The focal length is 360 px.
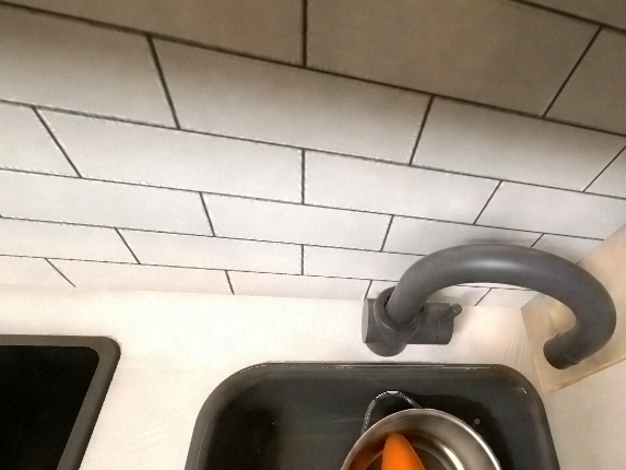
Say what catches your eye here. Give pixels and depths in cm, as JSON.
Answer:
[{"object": "carrot", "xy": [403, 465], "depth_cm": 23.0}, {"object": "tap spout", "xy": [415, 282], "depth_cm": 18.1}]

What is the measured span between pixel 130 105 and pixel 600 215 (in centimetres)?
23.7

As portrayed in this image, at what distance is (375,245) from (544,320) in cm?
15.8

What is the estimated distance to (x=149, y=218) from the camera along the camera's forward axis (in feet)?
0.732

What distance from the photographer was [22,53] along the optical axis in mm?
157

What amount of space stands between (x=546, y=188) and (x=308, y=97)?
0.126m

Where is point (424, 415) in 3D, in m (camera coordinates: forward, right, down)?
(0.236, 0.085, 0.134)

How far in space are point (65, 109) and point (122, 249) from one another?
98mm

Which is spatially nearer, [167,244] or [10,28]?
[10,28]

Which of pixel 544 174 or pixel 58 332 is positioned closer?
pixel 544 174

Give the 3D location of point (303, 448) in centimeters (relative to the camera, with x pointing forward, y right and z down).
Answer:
(27.2, 0.0, 16.7)

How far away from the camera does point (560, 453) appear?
8.09 inches

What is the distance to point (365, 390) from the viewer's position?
0.847ft

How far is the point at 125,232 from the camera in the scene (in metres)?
0.236

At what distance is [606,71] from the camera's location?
114mm

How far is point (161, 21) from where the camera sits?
0.138 metres

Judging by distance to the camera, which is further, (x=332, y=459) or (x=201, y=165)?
(x=332, y=459)

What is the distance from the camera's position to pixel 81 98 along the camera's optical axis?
6.60 inches
